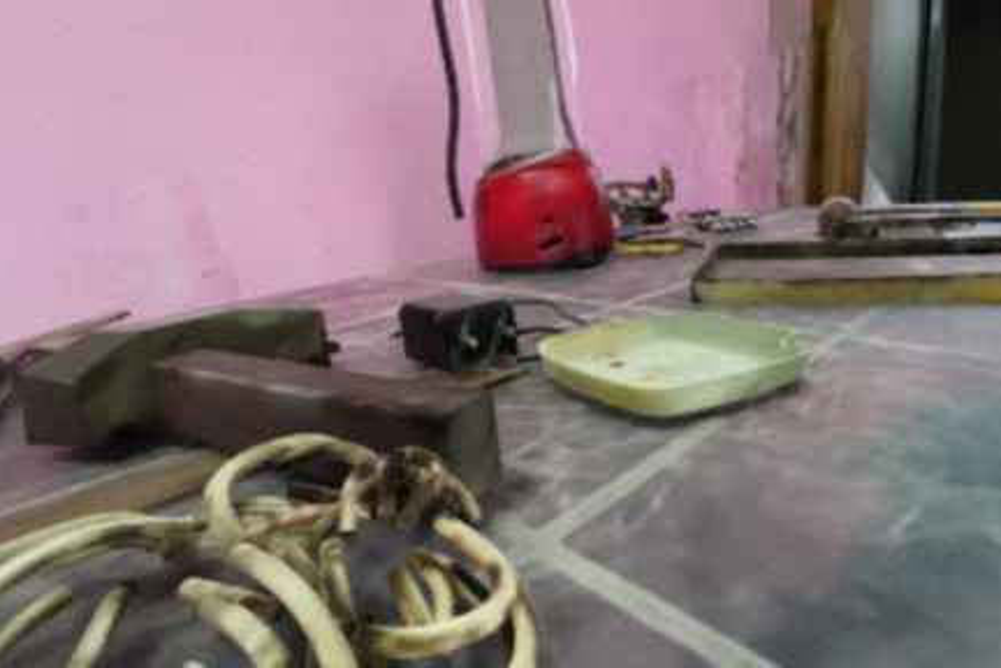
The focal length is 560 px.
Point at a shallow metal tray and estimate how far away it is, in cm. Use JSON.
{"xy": [846, 274], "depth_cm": 39.8}
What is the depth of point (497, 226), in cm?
51.5
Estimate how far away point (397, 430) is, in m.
0.141
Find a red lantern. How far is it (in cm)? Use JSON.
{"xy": [520, 172], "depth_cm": 50.5}
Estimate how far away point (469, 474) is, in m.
0.142
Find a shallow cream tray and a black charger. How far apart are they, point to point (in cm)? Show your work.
Shallow cream tray: pixel (626, 362), depth ≈ 25.5 cm
Black charger: pixel (457, 346), depth ≈ 24.9 cm
Offset across the image ≈ 7.6 cm
Depth offset = 25.5 − 24.9 = 0.6 cm
Distance = √(offset across the image² + depth offset²) = √(7.6² + 0.6²) = 7.6 cm
